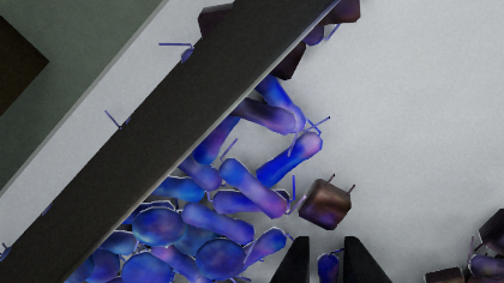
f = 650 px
Question: by how far is point (x=6, y=64) above or below the gripper axis in the wrist cam image
Answer: Approximately 8 mm up.

Question: How much left-right adjustment before the fingers are lined up with point (x=6, y=64)?
Answer: My estimate is 118 mm to the left.

Question: My fingers need to get to point (x=15, y=89). Left or right, up or down, forward or back, by how much each?
Answer: To get to point (x=15, y=89): 113 mm to the left, 2 mm up and 91 mm forward.

Question: Tell me the along-axis distance from the gripper's tips to point (x=6, y=64).
Answer: Around 100 mm forward.

